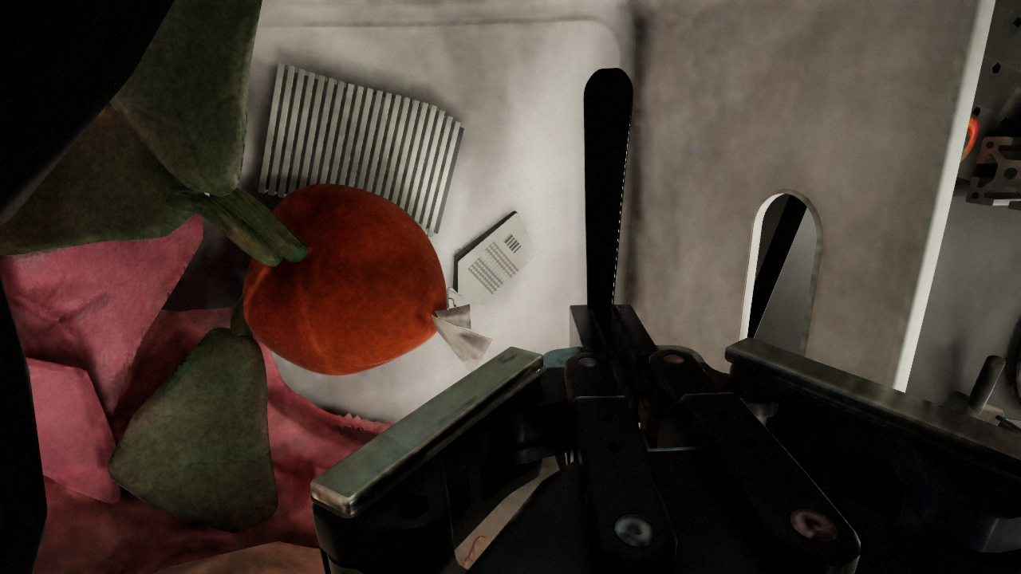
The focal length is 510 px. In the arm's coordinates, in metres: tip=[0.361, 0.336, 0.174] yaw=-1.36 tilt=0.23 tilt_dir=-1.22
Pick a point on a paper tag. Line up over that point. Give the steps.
Paper tag: pixel (473, 266)
Where the gripper would land: (521, 254)
Gap right in the image ≈ -0.027 m
Gap up in the image ≈ -0.005 m
Image right, in the arm's axes = (cos(yaw), sin(yaw)) = (cos(-1.36), sin(-1.36)) = (0.209, -0.978)
Image up, in the arm's axes = (-sin(yaw), cos(yaw)) = (0.978, 0.209)
Move = gap right × image right + gap up × image up = -0.027 × (0.209, -0.978) + (-0.005) × (0.978, 0.209) = (-0.011, 0.025) m
Target = tip + move = (0.361, 0.336) + (-0.011, 0.025) = (0.350, 0.361) m
Distance to move = √((-0.011)² + 0.025²) = 0.027 m
Lined up before moving (within 0.02 m)? 0.027 ≥ 0.02, so no
